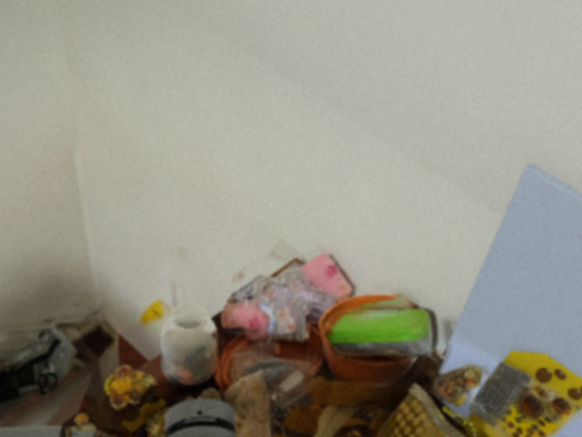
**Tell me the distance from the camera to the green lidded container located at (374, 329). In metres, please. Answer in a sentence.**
It's roughly 1.020 m from the lens.

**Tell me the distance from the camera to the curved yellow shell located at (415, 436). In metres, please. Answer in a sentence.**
It's roughly 0.896 m from the lens.

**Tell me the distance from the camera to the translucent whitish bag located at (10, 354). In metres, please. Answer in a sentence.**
It's roughly 1.644 m from the lens.

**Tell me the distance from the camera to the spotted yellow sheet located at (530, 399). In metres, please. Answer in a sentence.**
It's roughly 0.930 m from the lens.

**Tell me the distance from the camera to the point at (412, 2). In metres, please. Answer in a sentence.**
It's roughly 0.866 m from the lens.

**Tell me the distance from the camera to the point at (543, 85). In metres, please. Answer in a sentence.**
It's roughly 0.796 m from the lens.

